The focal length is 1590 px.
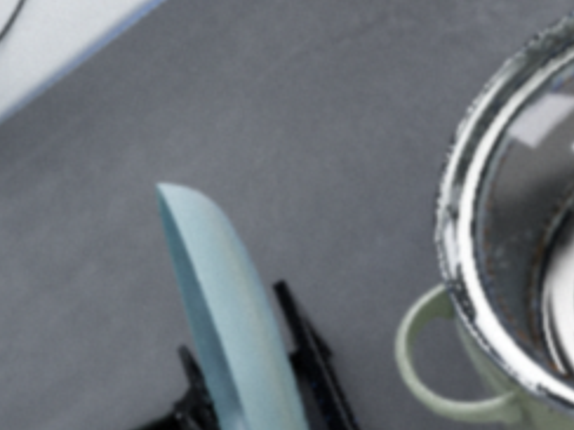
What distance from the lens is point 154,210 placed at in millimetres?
966

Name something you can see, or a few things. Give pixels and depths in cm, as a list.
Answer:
- blue plate (198, 240): 69.3 cm

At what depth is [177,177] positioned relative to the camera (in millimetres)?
974

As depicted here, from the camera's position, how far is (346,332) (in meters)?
0.876

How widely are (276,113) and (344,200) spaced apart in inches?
3.32

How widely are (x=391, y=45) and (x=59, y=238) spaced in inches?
9.27

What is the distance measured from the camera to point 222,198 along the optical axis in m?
0.954

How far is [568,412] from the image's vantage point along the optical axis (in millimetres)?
655

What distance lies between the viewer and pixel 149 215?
966mm

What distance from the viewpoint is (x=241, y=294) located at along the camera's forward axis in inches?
26.83

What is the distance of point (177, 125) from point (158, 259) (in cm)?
9.7

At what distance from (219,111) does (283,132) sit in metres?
0.049

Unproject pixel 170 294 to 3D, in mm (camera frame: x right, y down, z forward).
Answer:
(-68, 47, 929)

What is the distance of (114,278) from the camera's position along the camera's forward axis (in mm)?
949

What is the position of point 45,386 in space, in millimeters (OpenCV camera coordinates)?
(-141, 100, 923)
